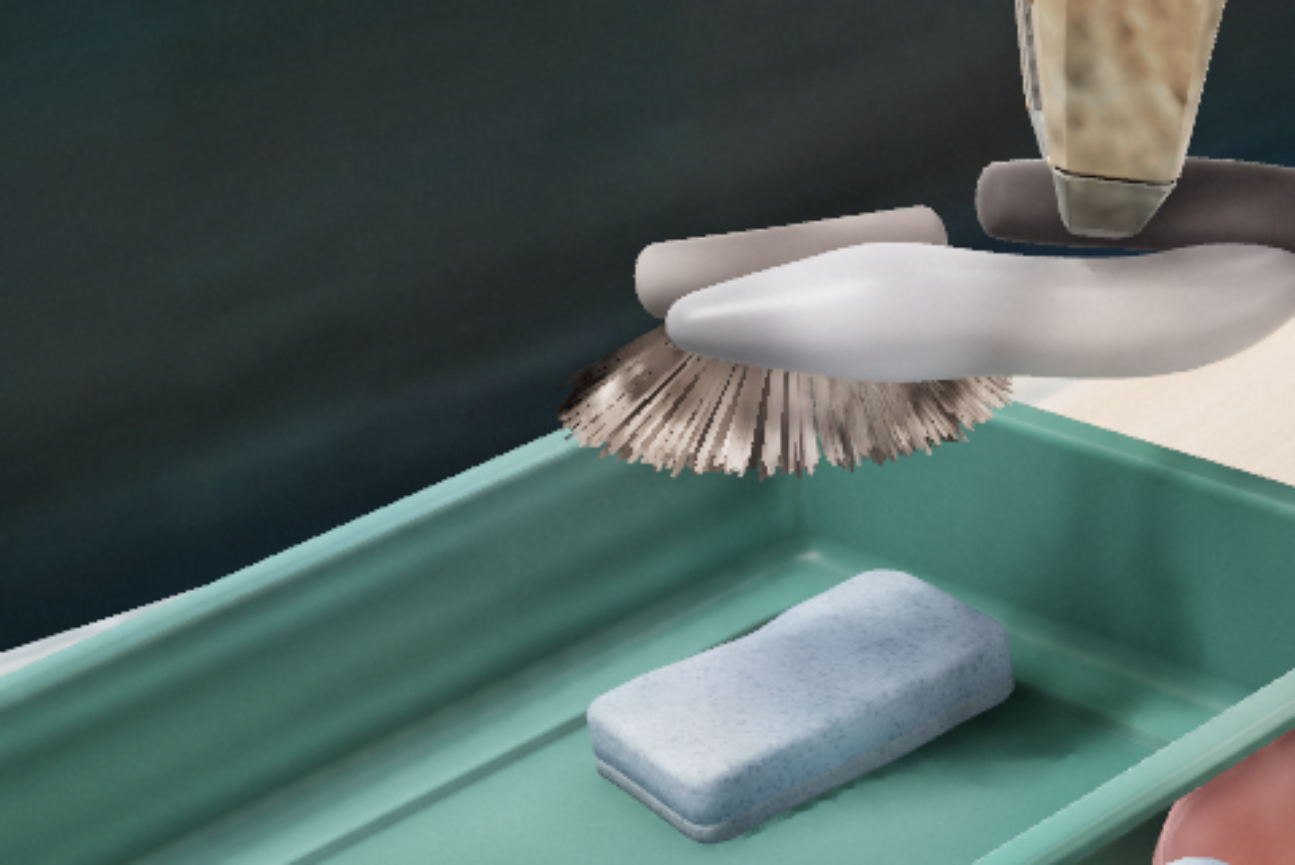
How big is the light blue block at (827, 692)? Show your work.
Actual span ≈ 11.3 cm
Edges: (619, 788), (990, 617)
Span in pixels = √((990 − 619)² + (788 − 617)²) = 409 px
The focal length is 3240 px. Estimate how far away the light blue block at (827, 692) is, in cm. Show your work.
Depth = focal length × actual span ÷ span in pixels = 3240 × 11.3 ÷ 409 = 89.5 cm
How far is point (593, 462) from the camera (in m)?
0.92
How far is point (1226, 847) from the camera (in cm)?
73.5
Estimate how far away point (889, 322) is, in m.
0.79
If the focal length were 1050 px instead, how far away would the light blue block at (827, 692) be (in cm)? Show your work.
Depth = focal length × actual span ÷ span in pixels = 1050 × 11.3 ÷ 409 = 29.0 cm
